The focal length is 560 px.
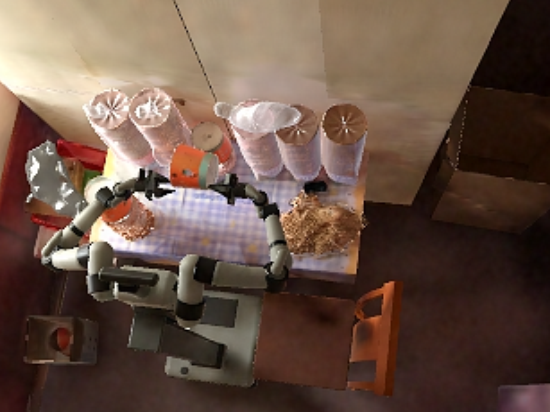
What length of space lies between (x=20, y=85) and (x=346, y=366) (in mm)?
1870

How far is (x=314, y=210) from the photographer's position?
2.412m

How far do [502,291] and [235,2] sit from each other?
2.132m

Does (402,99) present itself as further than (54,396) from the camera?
No

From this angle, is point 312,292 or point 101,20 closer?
point 101,20

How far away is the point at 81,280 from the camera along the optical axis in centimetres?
323.7

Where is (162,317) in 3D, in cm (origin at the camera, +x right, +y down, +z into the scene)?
(-38.3, 38.7, 186.2)

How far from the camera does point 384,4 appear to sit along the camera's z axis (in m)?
1.632

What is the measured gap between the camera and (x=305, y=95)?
216.4cm

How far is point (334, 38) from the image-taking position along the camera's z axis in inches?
71.27

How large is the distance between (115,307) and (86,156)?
0.854m

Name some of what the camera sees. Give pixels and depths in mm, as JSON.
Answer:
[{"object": "wooden chair", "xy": [292, 325], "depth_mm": 2599}, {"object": "shiny grey plastic bag", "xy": [51, 176], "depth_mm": 2770}, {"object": "dark grey box", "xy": [36, 344], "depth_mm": 2904}]

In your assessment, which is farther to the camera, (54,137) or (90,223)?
(54,137)

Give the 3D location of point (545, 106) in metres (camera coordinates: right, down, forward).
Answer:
(1.258, -0.448, 2.632)

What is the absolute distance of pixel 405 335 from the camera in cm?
294.9

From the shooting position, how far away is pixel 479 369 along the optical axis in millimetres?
2852

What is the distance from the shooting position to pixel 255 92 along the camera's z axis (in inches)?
86.36

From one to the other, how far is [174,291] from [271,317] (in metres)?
0.920
